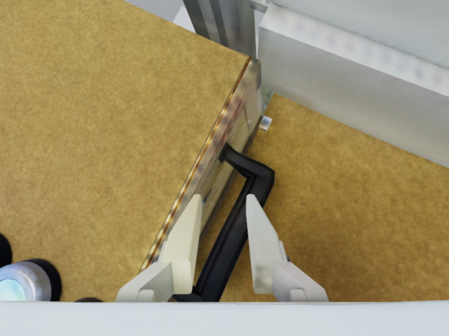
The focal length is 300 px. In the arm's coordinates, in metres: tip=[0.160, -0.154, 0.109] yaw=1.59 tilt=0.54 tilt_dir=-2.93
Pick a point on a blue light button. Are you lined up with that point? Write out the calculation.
Blue light button: pixel (37, 270)
Where the gripper would land: (243, 202)
Gap right in the picture ≈ -0.228 m
Gap up in the picture ≈ -0.075 m
Picture right, in the arm's axes = (cos(yaw), sin(yaw)) = (cos(1.59), sin(1.59)) = (-0.019, 1.000)
Picture up, in the arm's axes = (-sin(yaw), cos(yaw)) = (-1.000, -0.019)
Move = gap right * picture right + gap up * picture up = -0.228 * (-0.019, 1.000) + (-0.075) * (-1.000, -0.019) = (0.079, -0.227) m
New position = tip + move = (0.160, -0.154) + (0.079, -0.227) = (0.239, -0.381) m
Length of the move = sqrt(0.079^2 + (-0.227)^2) = 0.240 m
Lined up (within 0.02 m)? 0.240 >= 0.02, so no
